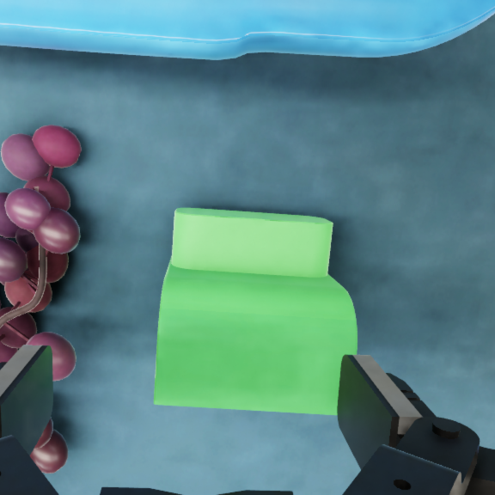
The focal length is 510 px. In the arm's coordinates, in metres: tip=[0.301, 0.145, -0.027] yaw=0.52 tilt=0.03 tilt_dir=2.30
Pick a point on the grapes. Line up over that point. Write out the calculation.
Grapes: pixel (48, 237)
Going straight down, the gripper lands at: (197, 362)
Gap right in the picture: about -0.057 m
Gap up in the picture: about 0.031 m
Picture right, in the arm's axes = (cos(yaw), sin(yaw)) = (cos(0.52), sin(0.52)) = (0.868, 0.497)
Picture up, in the arm's axes = (-sin(yaw), cos(yaw)) = (-0.497, 0.868)
Move = gap right * picture right + gap up * picture up = -0.057 * (0.868, 0.497) + 0.031 * (-0.497, 0.868) = (-0.065, -0.001) m
Goal = tip + move = (0.301, 0.145) + (-0.065, -0.001) = (0.236, 0.144) m
Length of the move = sqrt((-0.065)^2 + (-0.001)^2) = 0.065 m
Lined up before moving (within 0.02 m)? 0.065 >= 0.02, so no
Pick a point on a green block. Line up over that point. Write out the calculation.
Green block: pixel (249, 283)
Going straight down, the gripper lands at: (197, 362)
Gap right in the picture: about 0.017 m
Gap up in the picture: about 0.021 m
Picture right, in the arm's axes = (cos(yaw), sin(yaw)) = (cos(0.52), sin(0.52)) = (0.868, 0.497)
Picture up, in the arm's axes = (-sin(yaw), cos(yaw)) = (-0.497, 0.868)
Move = gap right * picture right + gap up * picture up = 0.017 * (0.868, 0.497) + 0.021 * (-0.497, 0.868) = (0.004, 0.027) m
Goal = tip + move = (0.301, 0.145) + (0.004, 0.027) = (0.305, 0.172) m
Length of the move = sqrt(0.004^2 + 0.027^2) = 0.027 m
Lined up before moving (within 0.02 m)? 0.027 >= 0.02, so no
